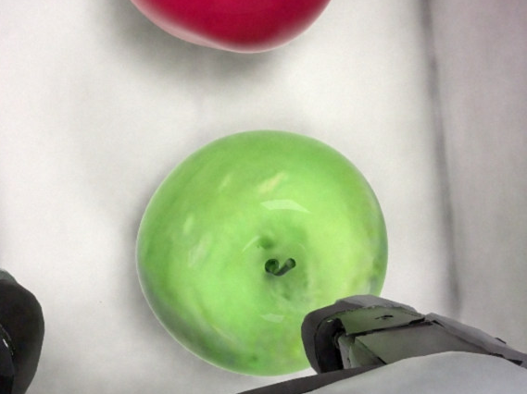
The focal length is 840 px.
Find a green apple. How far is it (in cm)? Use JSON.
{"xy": [293, 198], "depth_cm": 25.5}
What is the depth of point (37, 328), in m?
0.188
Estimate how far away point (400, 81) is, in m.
0.317
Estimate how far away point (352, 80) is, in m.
0.316
